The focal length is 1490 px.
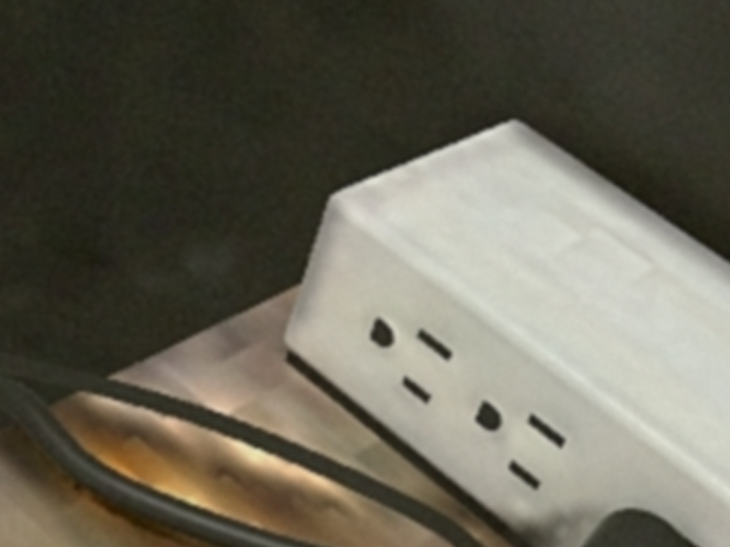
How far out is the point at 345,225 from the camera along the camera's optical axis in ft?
1.029

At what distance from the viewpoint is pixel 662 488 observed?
11.10 inches

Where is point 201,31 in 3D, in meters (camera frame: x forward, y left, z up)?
(0.406, 0.044, 0.065)

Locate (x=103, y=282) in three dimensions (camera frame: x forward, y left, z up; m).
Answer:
(0.454, 0.080, -0.003)

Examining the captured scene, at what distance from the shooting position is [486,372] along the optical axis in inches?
11.86

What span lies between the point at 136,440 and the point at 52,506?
0.026m

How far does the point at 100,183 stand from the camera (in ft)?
1.435

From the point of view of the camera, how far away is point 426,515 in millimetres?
314

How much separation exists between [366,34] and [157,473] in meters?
0.139

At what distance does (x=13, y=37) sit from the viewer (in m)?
0.418

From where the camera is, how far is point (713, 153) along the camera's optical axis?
34.5 cm

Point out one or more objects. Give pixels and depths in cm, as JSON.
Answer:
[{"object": "white power outlet box", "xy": [635, 479], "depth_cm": 28.5}]

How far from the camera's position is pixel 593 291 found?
312mm
